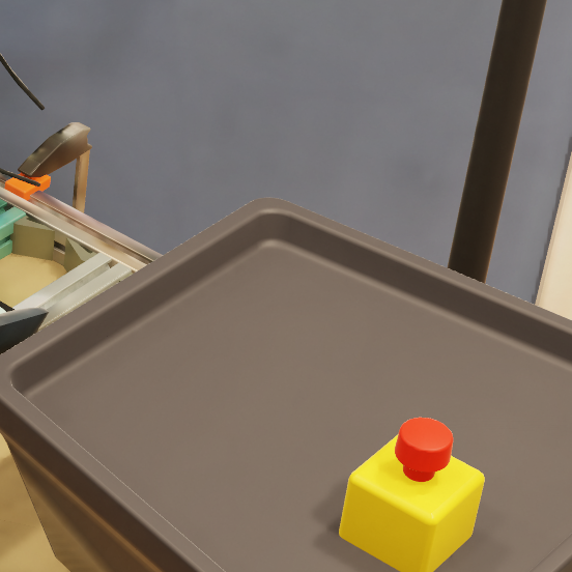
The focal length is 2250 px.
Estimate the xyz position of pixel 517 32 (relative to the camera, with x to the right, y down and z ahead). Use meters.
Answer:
(0.178, -0.195, 1.740)

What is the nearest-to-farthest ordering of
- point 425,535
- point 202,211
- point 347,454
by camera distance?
point 425,535 → point 347,454 → point 202,211

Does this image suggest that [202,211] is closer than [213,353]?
No

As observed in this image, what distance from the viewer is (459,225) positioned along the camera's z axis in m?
1.854

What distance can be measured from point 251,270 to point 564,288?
132.6cm

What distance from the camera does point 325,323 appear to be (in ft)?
5.675

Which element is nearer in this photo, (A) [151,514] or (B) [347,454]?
(A) [151,514]

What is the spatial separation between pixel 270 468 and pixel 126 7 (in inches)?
50.80

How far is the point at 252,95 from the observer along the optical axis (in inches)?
112.42

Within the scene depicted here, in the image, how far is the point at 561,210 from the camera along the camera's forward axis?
295.8cm

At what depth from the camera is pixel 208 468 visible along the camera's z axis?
1571mm

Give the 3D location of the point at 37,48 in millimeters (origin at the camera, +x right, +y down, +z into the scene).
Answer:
(-309, -296, 2789)

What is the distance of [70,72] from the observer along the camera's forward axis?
110.72 inches

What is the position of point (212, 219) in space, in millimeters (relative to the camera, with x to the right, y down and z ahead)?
(-96, -88, 2960)

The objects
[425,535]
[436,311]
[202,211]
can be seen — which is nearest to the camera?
[425,535]

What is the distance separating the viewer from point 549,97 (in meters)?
2.898

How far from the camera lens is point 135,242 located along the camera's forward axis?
6.646 feet

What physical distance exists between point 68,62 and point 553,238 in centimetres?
68.7

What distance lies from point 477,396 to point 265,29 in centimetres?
120.4

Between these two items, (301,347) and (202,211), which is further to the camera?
(202,211)

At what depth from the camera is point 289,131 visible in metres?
2.891

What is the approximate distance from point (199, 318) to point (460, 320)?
0.674 ft

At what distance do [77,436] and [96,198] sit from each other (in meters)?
1.366
